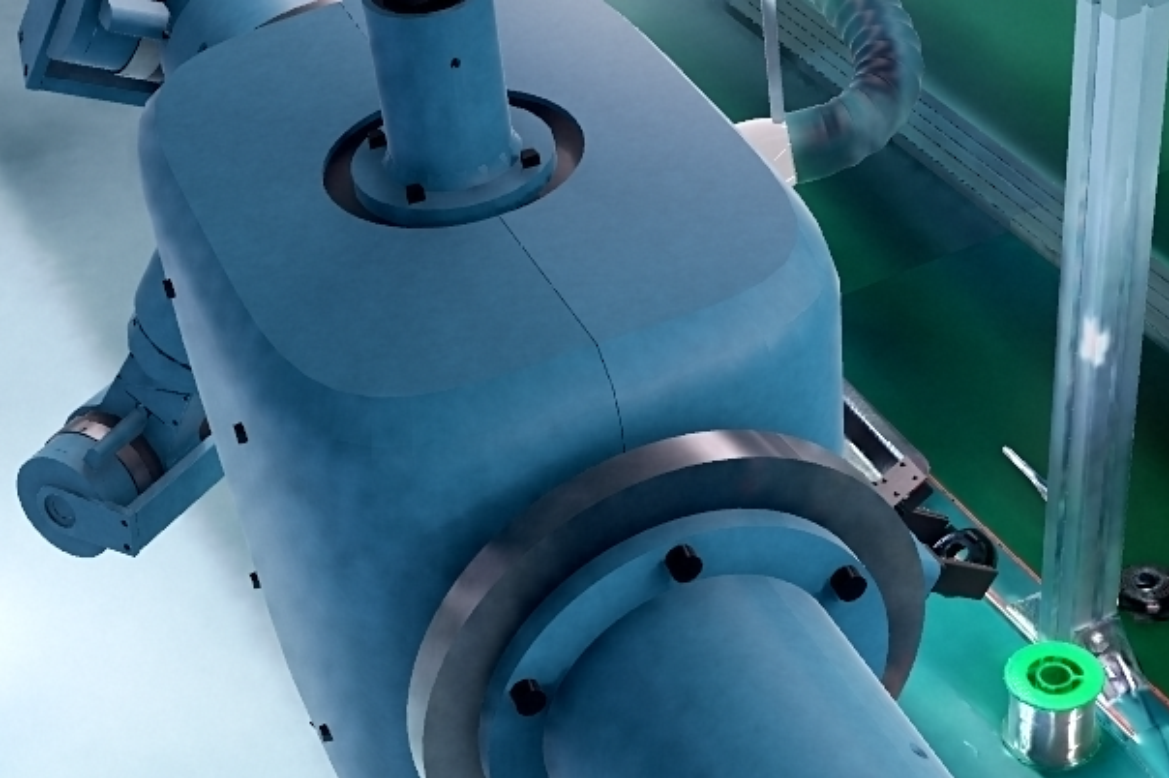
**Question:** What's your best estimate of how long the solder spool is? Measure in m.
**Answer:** 0.09 metres or so.

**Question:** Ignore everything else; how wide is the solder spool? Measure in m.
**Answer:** Looks like 0.05 metres.

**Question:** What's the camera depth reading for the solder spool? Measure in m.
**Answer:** Estimated at 1.48 metres.

